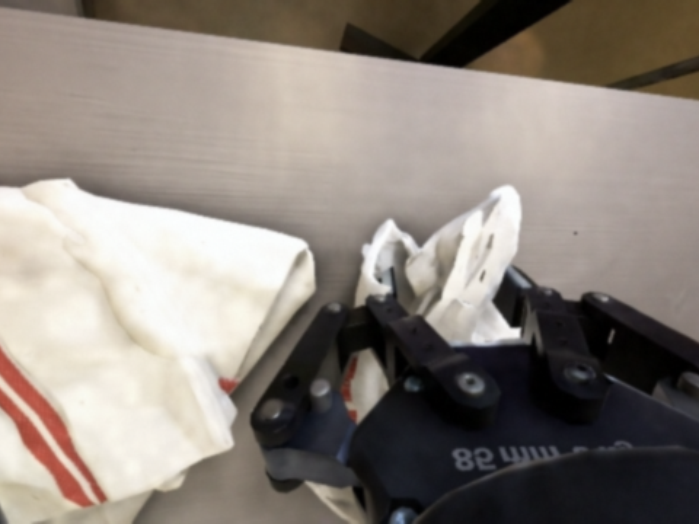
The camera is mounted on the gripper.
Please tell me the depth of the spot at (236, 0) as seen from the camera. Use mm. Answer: 859
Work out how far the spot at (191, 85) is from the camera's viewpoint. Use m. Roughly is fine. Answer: 0.13
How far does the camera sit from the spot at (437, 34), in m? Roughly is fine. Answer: 0.94
